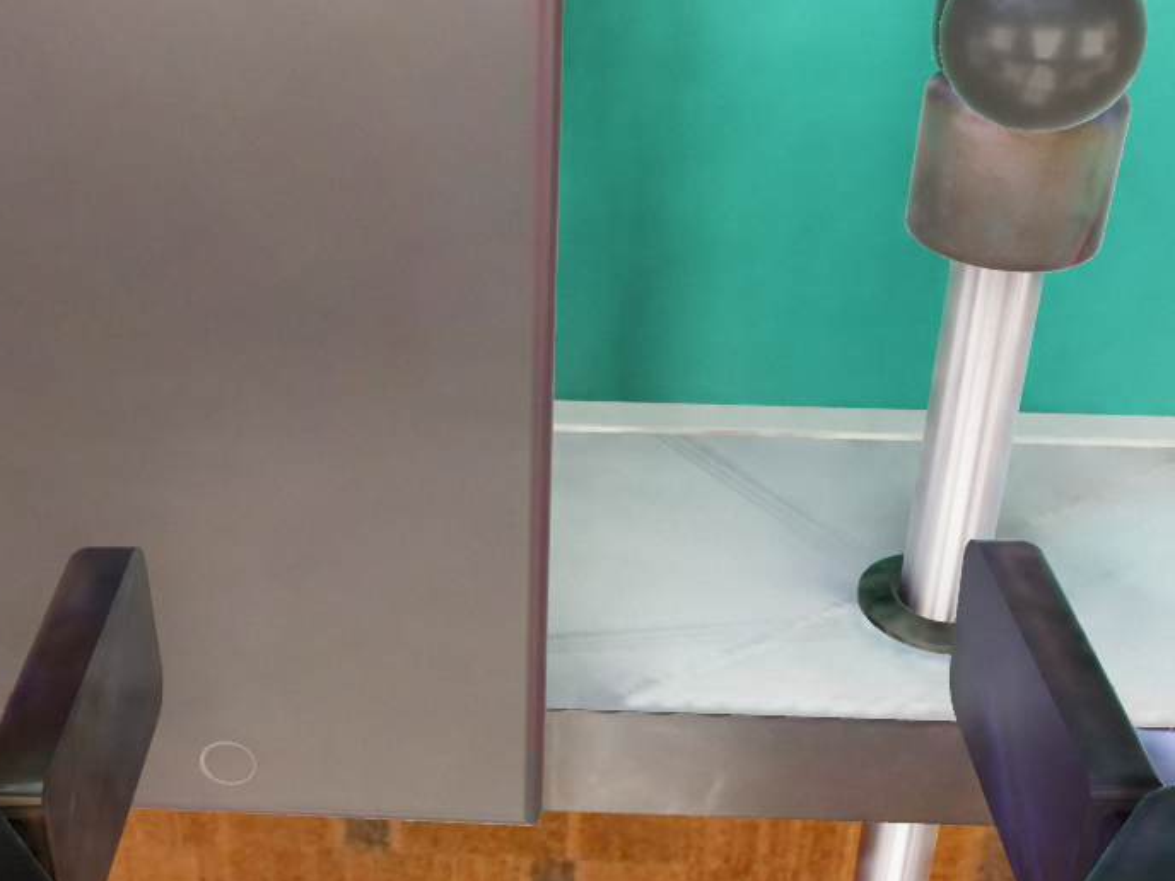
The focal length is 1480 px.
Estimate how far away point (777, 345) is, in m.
0.352
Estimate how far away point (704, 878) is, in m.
1.441
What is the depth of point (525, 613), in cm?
24.8
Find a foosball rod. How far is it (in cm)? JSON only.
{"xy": [1011, 190], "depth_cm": 23.5}
